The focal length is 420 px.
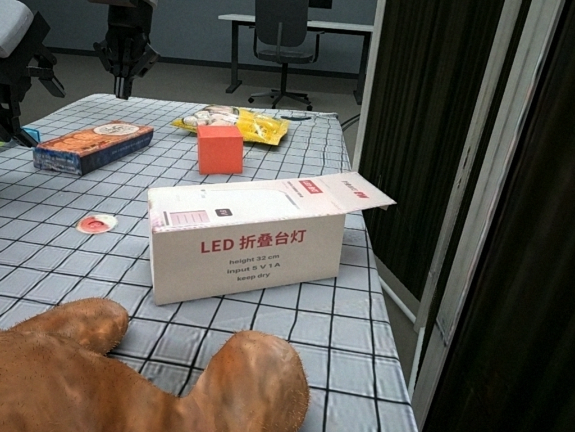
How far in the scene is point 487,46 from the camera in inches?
39.28

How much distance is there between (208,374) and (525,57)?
551 mm

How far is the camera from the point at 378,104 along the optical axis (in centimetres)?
146.6

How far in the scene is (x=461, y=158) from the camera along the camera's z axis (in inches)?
43.24

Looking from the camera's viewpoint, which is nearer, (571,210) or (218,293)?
(218,293)

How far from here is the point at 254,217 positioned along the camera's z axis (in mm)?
414

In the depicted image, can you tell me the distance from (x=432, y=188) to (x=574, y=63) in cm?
74.3

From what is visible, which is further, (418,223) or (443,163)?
(418,223)

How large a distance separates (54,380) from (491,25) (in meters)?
1.098

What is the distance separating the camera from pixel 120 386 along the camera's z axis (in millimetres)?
271

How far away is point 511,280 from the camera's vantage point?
0.625m

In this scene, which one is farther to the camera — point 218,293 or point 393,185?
point 393,185

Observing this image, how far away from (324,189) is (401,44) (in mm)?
1017

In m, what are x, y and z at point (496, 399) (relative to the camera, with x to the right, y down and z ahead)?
(0.346, 0.303, 0.695)

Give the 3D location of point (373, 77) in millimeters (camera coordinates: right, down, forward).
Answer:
(304, -486, 1479)

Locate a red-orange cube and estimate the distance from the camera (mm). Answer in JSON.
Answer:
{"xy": [217, 143], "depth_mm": 702}

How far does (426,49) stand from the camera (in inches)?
47.35

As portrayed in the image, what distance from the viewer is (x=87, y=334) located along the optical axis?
12.97 inches
